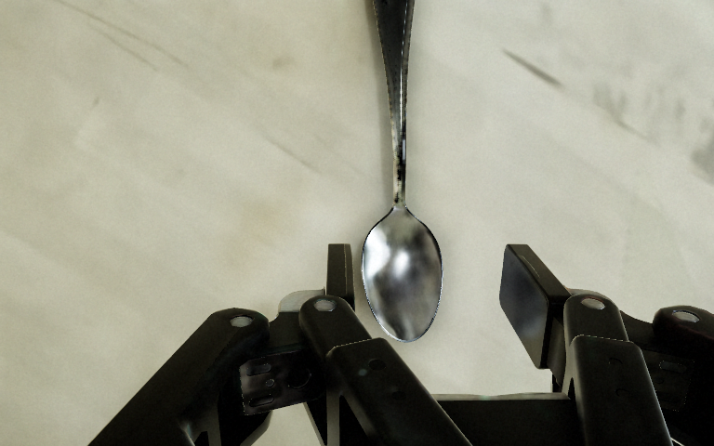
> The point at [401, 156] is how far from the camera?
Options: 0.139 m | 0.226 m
0.226 m
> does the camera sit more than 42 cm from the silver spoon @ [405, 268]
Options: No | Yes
No
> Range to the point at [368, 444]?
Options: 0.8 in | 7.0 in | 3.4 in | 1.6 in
3.4 in
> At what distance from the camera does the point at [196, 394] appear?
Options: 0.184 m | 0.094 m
0.094 m
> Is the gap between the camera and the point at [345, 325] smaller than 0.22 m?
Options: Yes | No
Yes
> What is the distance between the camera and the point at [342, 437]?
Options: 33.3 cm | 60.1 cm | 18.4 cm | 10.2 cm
10.2 cm
